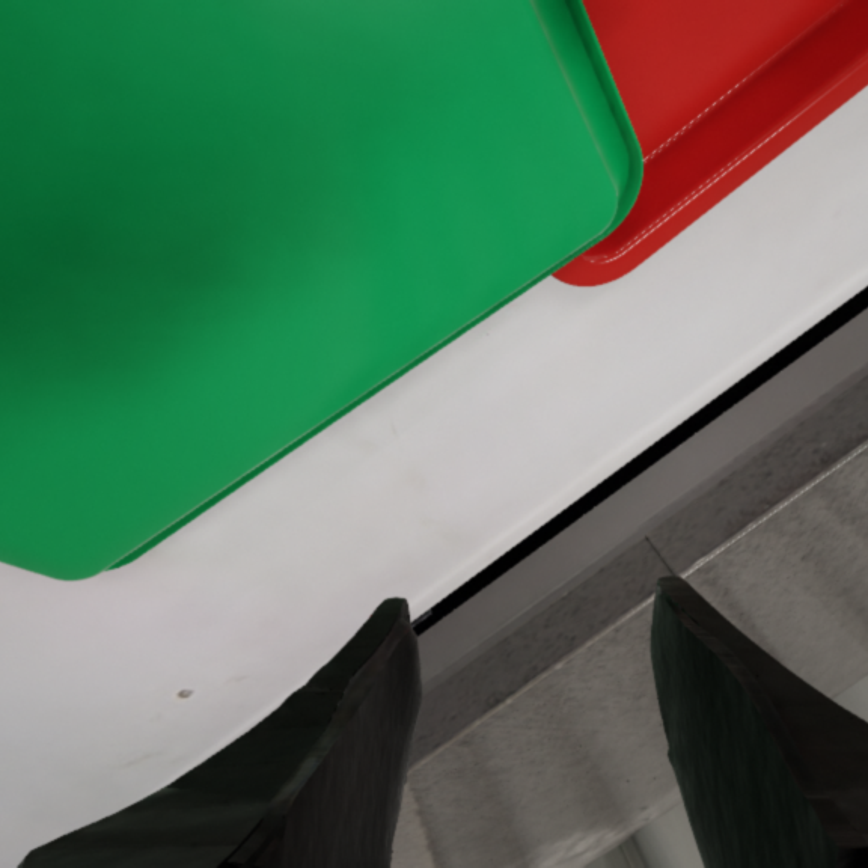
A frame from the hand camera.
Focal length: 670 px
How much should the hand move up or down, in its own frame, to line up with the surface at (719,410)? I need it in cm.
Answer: It's 7.2 centimeters down in the gripper's frame.
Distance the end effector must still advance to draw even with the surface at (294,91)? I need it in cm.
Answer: 10.3 centimeters along the approach axis.
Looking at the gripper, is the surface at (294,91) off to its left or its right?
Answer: Hmm, left.
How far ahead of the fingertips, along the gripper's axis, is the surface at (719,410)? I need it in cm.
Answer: Looks like 36.8 centimeters.
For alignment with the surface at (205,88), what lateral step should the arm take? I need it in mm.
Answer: Probably 89 millimeters left.
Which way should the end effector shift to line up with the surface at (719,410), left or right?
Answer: For the surface at (719,410), it's right.
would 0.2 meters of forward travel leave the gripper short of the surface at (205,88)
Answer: No
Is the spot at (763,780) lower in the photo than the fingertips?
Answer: Yes.
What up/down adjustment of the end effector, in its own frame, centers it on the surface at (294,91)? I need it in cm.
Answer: Go 10.2 centimeters up.
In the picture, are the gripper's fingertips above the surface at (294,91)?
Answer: No.
